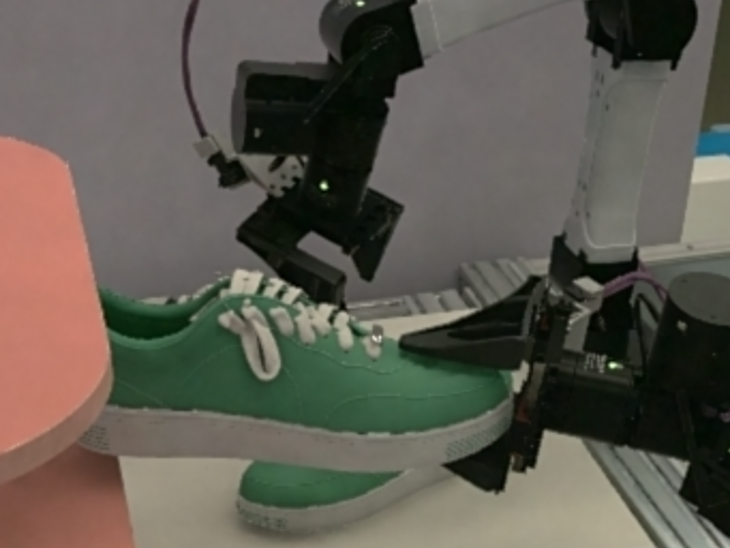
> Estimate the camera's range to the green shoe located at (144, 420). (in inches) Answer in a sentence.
I'd say 26.9 in.
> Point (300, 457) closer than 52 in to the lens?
Yes.
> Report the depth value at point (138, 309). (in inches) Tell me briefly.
28.0 in from the camera.
